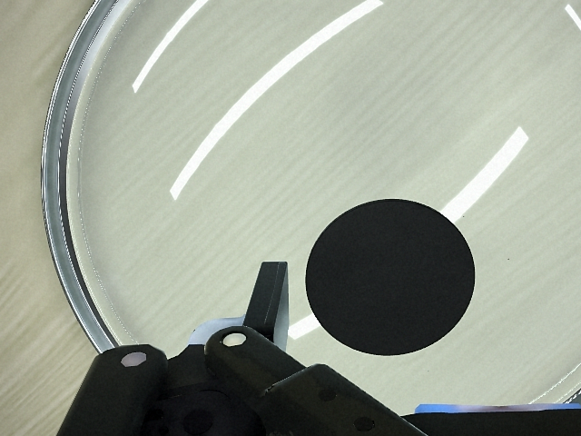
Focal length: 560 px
In the gripper's frame of reference, is the surface at 65,108 up or down from the jaws' axis, and how much in centimeters? Number only. Use signs: + is down. Answer: -3.9
Along the approach axis, how far is the surface at 65,108 ahead of the jaws in centimeters? Number only. Answer: 6.8
You're trying to reach the surface at 65,108. Move left or right? Answer: left
